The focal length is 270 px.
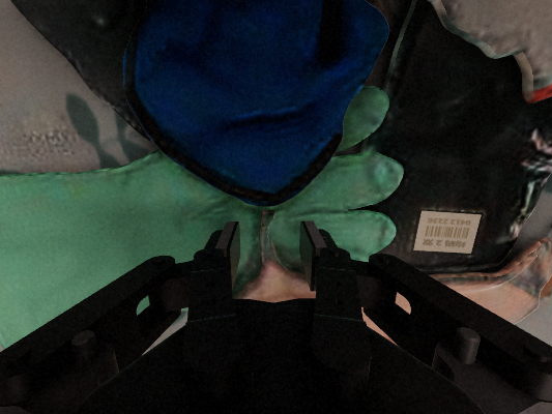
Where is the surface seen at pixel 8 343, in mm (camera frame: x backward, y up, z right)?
(-189, -98, -192)

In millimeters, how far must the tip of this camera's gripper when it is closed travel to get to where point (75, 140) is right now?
129

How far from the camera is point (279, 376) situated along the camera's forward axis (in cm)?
6.0

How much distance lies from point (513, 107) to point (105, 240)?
0.794ft

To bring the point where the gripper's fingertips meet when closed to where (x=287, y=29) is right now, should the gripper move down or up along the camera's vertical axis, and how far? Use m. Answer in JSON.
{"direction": "up", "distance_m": 0.106}

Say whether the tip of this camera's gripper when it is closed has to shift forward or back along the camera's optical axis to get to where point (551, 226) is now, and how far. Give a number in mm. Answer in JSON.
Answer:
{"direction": "forward", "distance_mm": 29}

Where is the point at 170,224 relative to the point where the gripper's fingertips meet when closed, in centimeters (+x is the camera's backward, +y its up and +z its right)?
(-1.4, 0.9, -6.2)

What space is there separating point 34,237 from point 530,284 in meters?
0.32

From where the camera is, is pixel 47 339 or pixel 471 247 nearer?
pixel 47 339

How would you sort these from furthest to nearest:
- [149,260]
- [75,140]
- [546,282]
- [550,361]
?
[546,282], [75,140], [149,260], [550,361]

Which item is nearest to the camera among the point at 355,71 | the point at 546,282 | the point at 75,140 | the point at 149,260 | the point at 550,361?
the point at 550,361

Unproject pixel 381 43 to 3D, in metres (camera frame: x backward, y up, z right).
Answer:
(-0.132, 0.077, 0.050)

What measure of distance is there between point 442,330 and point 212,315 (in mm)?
66

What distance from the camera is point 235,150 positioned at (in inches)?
5.78

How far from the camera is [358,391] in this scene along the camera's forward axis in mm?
54

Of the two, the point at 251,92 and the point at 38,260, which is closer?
the point at 251,92

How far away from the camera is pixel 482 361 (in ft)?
0.24

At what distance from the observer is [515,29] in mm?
125

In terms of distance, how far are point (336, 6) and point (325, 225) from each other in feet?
0.37

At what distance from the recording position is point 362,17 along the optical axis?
0.443ft

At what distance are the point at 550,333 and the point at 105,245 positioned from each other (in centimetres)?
31.7

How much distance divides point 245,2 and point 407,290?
144 mm

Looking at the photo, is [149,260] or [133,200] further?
[133,200]

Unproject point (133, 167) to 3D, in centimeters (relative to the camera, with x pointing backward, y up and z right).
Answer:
(-15.6, 2.3, -8.3)

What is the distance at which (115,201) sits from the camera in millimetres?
161

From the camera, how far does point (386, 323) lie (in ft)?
0.34

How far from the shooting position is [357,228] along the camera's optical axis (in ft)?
0.51
